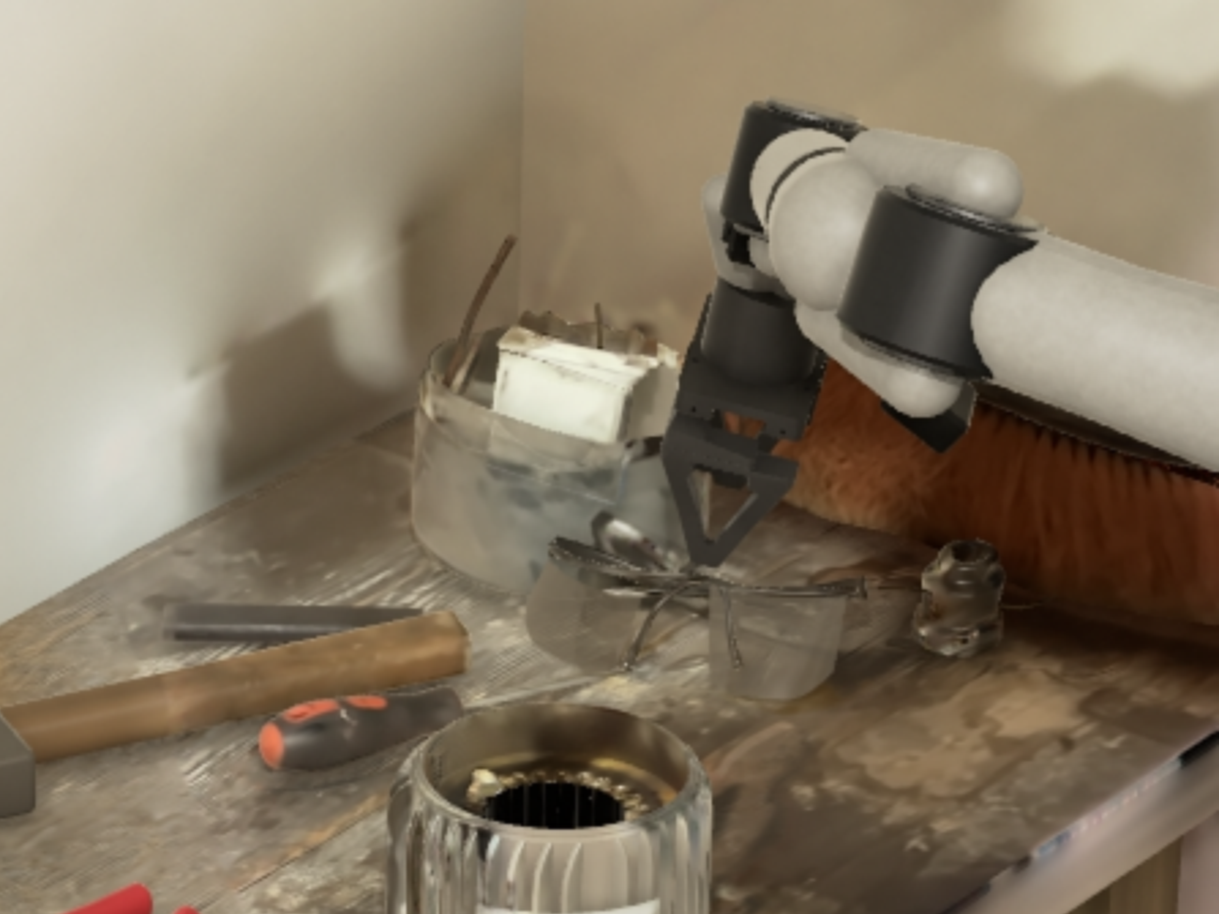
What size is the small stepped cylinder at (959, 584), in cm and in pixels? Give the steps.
Physical size ≈ 6.0 cm
Edges: (956, 654), (962, 540)
Size in pixels = √((962 − 956)² + (654 − 540)²) = 114 px
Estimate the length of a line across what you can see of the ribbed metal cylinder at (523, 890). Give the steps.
Physical size ≈ 15.0 cm
Edges: (384, 890), (709, 890)
Size in pixels = 709 − 384 = 325 px
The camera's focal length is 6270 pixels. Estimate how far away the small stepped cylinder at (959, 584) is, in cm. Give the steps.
Depth = focal length × physical size ÷ size in pixels = 6270 × 6.0 ÷ 114 = 330.0 cm
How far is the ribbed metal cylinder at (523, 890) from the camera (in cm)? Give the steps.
Depth = focal length × physical size ÷ size in pixels = 6270 × 15.0 ÷ 325 = 289.4 cm
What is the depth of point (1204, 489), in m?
3.205
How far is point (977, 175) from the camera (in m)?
2.669
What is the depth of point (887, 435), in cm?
330.5
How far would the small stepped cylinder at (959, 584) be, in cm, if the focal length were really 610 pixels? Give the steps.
Depth = focal length × physical size ÷ size in pixels = 610 × 6.0 ÷ 114 = 32.1 cm
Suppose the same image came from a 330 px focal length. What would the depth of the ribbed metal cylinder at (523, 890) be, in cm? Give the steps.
Depth = focal length × physical size ÷ size in pixels = 330 × 15.0 ÷ 325 = 15.2 cm
